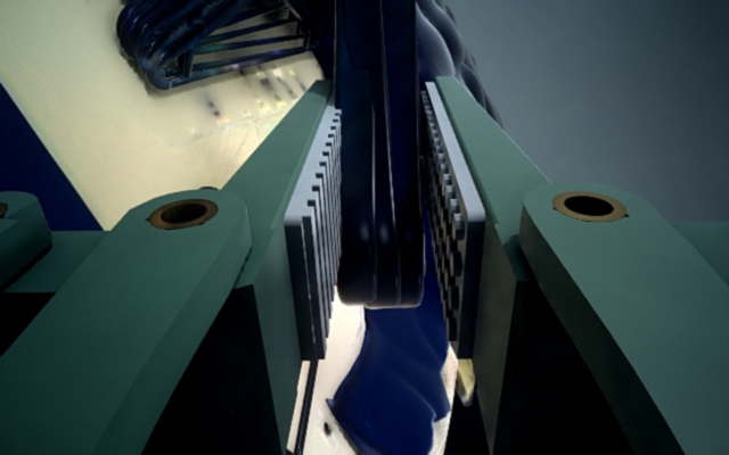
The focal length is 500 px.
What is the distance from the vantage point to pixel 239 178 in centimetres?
6.3

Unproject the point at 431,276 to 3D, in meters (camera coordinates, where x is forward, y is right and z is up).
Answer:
(0.728, 0.098, -0.073)

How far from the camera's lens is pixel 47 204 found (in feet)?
0.920

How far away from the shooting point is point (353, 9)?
9.6 cm

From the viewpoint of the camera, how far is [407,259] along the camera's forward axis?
0.311 ft

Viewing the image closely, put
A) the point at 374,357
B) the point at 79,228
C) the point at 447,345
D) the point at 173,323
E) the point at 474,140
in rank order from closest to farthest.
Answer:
1. the point at 173,323
2. the point at 474,140
3. the point at 79,228
4. the point at 374,357
5. the point at 447,345

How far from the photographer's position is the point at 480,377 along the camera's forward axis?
2.33 inches

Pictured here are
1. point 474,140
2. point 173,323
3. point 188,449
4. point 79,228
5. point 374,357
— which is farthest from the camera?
point 374,357

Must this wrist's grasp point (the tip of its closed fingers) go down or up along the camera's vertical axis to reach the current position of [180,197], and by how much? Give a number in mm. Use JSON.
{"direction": "down", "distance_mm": 20}

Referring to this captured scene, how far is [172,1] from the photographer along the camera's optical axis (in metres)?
0.401

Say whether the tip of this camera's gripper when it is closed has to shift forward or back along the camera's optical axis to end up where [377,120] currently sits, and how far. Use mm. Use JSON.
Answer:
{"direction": "back", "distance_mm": 22}

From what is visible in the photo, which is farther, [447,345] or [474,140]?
[447,345]

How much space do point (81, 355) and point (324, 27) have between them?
2.381 feet

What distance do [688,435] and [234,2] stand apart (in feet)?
1.616

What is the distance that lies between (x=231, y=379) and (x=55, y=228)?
284mm

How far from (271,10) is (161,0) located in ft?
0.808

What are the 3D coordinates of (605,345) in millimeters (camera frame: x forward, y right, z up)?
(29, 14, -7)

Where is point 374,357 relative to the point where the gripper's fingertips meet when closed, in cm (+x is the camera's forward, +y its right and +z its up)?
(42.1, 0.6, -16.4)

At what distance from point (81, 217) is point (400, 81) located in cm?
26.5

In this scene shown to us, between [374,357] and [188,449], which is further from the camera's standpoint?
[374,357]

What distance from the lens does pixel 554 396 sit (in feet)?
0.153

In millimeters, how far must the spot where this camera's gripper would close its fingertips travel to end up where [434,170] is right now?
35

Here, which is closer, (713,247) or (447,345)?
(713,247)

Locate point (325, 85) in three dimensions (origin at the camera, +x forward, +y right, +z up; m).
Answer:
(0.108, -0.009, 0.031)

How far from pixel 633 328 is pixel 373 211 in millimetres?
64

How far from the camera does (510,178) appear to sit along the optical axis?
2.38 inches

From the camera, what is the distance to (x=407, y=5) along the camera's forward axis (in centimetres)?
10.2
